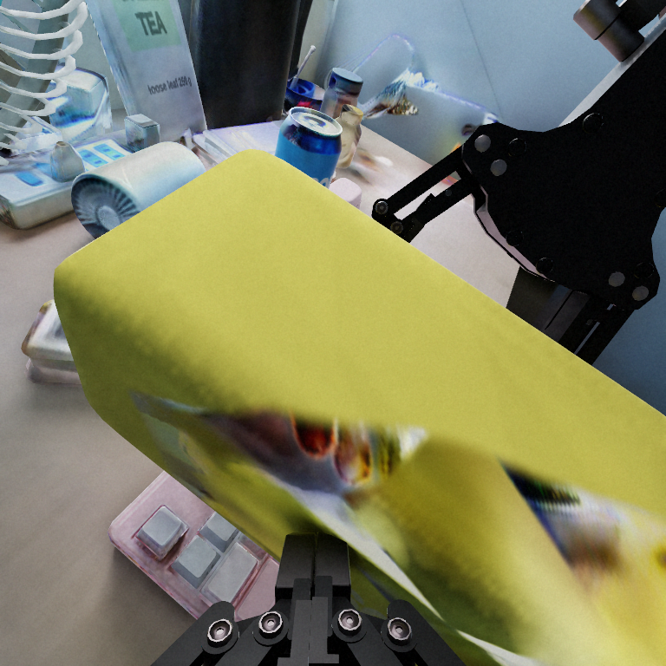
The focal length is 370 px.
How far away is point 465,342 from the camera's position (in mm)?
114

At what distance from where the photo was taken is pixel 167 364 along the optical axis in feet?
0.309

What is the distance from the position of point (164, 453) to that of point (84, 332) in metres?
0.053

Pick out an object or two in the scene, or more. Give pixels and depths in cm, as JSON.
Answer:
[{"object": "fan", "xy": [9, 127], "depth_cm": 16.4}]

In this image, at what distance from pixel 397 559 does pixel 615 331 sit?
0.400 ft

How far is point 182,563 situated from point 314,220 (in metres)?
0.172

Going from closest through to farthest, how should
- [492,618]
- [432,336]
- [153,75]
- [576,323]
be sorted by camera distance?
[492,618]
[432,336]
[576,323]
[153,75]

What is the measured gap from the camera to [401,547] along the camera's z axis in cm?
8.8

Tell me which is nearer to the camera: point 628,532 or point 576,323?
point 628,532

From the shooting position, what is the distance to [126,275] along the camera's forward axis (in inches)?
3.89

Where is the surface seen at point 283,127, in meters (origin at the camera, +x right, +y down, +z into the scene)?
(-0.049, -0.203, 0.365)

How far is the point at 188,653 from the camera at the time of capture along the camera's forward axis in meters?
0.070

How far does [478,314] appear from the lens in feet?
0.398

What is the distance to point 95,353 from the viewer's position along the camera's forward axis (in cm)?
10.9

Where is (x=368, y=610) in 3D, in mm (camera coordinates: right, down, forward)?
(12, 92, 123)

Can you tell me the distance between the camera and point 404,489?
90mm

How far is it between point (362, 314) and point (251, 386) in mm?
39

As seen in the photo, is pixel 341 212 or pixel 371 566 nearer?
pixel 371 566
